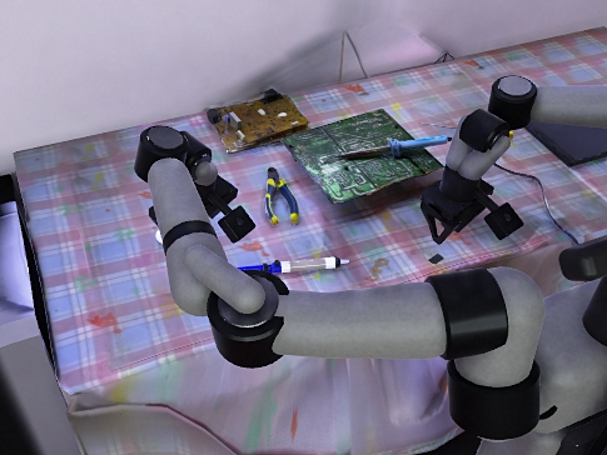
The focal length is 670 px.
Operator: what depth is the soldering iron near (434,141) at
Give it in meters. Number only.
Robot: 1.32
Operator: what depth is the large green circuit board near (358,171) at
Give it in meters. Number only.
Robot: 1.30
Operator: what depth is the brown circuit board near (274,114) at
Give it in meters. Number only.
Robot: 1.47
